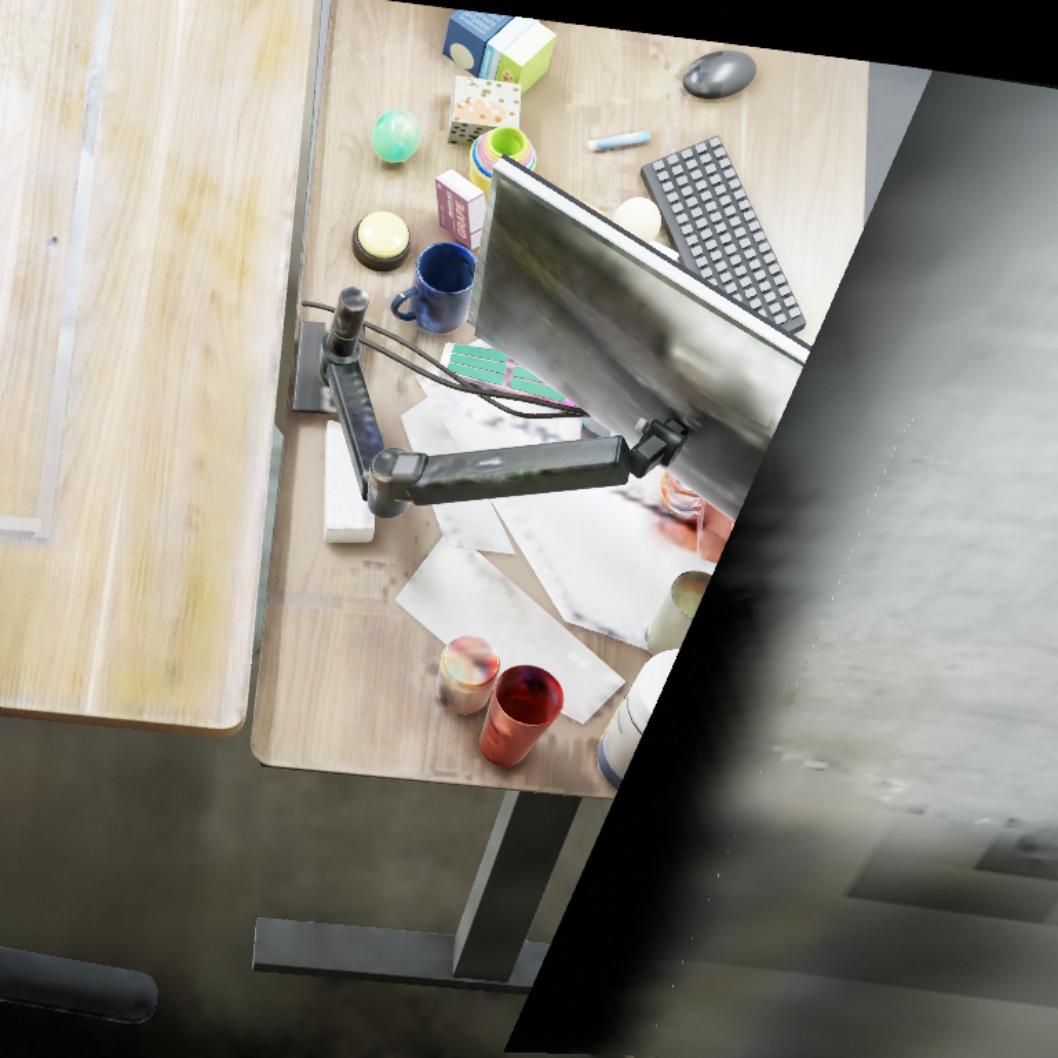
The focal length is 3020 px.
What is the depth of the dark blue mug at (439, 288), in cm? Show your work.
Actual size ≈ 12.0 cm
Endpoints: (419, 329), (461, 246)
Apparent size = sqrt((461 - 419)^2 + (329 - 246)^2) = 93 px
Depth = focal length * actual size / apparent size = 3020 * 12.0 / 93 = 389.7 cm
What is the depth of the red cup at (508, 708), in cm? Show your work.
Actual size ≈ 7.5 cm
Endpoints: (491, 694), (541, 735)
Apparent size = sqrt((541 - 491)^2 + (735 - 694)^2) = 65 px
Depth = focal length * actual size / apparent size = 3020 * 7.5 / 65 = 348.5 cm
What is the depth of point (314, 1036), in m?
4.206
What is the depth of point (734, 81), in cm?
412.5
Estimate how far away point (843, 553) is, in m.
3.020
